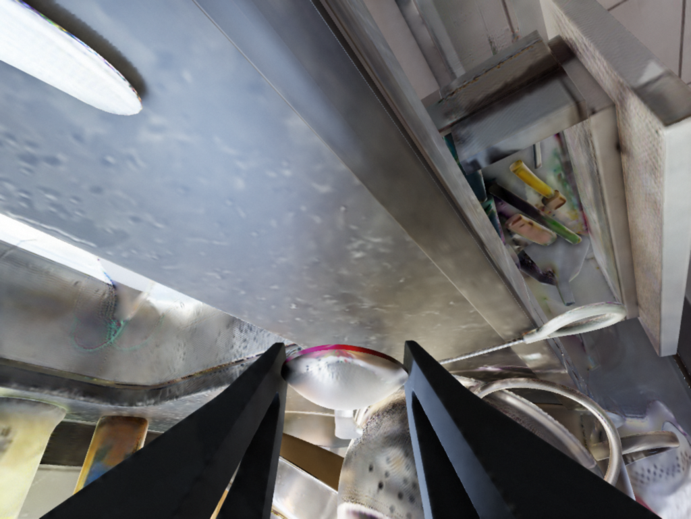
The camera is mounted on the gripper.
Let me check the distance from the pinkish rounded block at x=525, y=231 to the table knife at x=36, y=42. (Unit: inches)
18.2 in.
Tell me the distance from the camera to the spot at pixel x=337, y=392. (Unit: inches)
3.6 in.
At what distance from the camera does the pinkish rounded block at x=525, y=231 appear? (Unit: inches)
17.3 in.
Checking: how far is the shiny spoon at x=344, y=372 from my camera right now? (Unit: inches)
3.3 in.
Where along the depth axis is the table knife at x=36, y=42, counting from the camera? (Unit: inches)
3.2 in.
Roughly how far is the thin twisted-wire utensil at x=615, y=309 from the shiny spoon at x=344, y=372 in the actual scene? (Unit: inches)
5.6 in.
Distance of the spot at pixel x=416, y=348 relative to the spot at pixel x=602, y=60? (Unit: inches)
8.8 in.
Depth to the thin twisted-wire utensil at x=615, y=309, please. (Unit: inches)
6.2 in.
